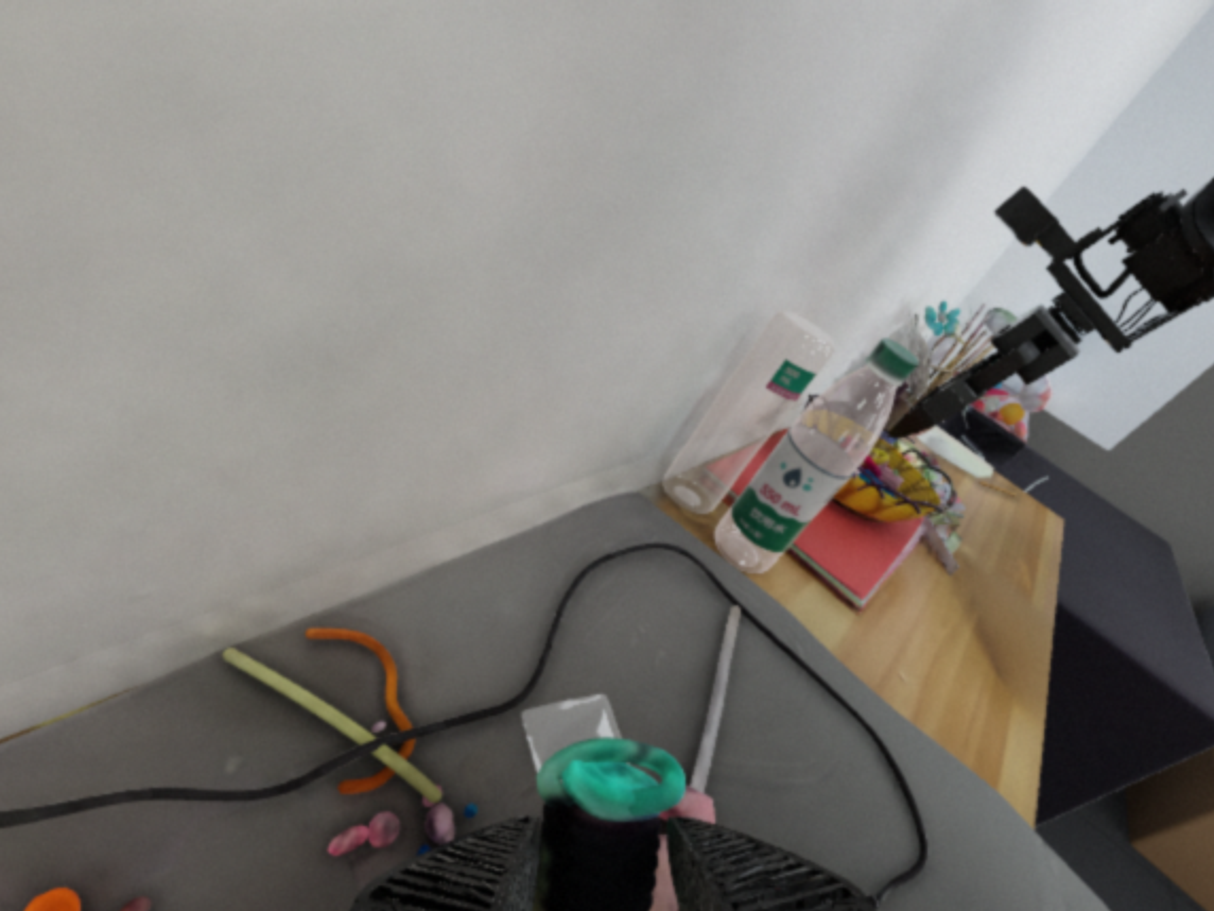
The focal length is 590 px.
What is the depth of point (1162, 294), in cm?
50.9
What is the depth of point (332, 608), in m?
0.342
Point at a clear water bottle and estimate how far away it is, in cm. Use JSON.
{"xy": [811, 447], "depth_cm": 47.0}
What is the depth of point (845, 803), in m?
0.374
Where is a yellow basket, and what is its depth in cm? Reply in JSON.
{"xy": [862, 497], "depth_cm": 67.0}
